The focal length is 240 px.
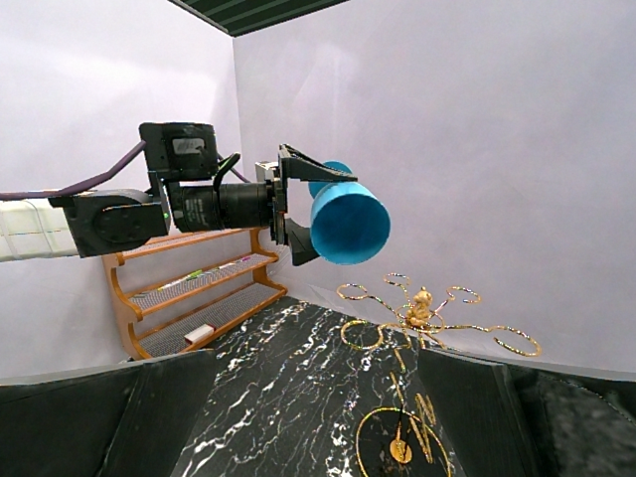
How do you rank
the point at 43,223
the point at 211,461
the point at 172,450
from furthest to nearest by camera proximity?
the point at 211,461, the point at 43,223, the point at 172,450

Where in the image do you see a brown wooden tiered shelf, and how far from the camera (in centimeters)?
(127,311), 57.4 centimeters

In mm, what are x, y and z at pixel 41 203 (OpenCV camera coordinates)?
(-238, -30, 203)

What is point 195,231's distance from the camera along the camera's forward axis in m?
0.282

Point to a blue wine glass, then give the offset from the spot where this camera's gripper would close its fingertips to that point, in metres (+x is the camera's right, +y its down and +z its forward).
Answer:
(354, 235), offset (0.045, -0.047, 0.207)

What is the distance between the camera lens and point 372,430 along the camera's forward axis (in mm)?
451

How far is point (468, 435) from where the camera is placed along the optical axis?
2.73 inches

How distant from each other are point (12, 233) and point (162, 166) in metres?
0.129

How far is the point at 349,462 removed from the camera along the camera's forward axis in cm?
41.9

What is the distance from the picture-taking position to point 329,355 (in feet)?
2.155

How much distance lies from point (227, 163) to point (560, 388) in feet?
0.889

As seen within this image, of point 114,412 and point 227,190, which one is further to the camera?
point 227,190

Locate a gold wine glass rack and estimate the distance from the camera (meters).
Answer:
[393, 439], 0.437 meters

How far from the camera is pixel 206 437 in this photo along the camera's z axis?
0.455 metres

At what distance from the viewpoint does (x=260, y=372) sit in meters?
0.601

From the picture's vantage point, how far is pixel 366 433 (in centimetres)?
44.6

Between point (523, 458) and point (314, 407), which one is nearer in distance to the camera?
point (523, 458)

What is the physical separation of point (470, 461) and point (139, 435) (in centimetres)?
9.1

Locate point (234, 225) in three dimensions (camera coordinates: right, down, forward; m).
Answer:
(-0.101, -0.016, 0.283)

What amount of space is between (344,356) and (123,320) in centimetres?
58.3
